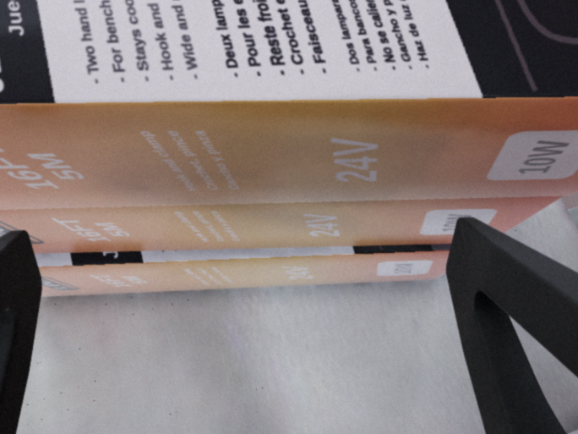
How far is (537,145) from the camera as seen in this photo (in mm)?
123

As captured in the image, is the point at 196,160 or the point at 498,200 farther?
the point at 498,200

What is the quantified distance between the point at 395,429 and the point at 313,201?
5.14 inches

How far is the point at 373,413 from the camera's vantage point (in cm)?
24.3

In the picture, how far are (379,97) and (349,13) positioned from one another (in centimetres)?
1.6

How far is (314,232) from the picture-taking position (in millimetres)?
186

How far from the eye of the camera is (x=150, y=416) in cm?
23.7

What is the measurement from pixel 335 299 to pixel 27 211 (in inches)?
5.38

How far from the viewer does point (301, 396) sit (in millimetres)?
243

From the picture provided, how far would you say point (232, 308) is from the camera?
9.87 inches

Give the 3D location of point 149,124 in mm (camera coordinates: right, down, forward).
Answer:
(-24, -16, 105)

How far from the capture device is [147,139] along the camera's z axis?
0.362 feet

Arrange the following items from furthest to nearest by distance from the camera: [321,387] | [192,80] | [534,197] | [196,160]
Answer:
1. [321,387]
2. [534,197]
3. [196,160]
4. [192,80]

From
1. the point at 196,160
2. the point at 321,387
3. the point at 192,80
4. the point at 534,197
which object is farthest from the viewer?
the point at 321,387

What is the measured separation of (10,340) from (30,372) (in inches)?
5.87

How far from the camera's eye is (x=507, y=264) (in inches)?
3.83

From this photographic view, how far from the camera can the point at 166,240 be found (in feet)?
0.616

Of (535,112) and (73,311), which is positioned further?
(73,311)

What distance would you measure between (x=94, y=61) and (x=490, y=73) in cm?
6.5

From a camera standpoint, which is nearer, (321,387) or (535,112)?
(535,112)

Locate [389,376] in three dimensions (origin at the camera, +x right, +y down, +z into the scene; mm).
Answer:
(40, 64, 248)

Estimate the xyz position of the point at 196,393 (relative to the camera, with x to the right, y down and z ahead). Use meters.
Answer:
(-0.036, 0.069, 0.240)

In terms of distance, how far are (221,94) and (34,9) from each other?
34 mm
